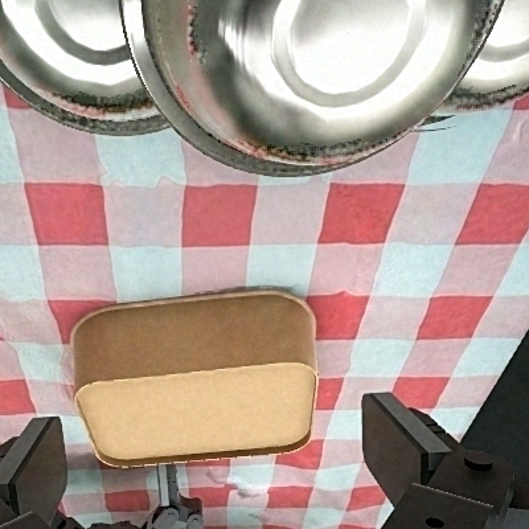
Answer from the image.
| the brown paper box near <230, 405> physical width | 140 mm |
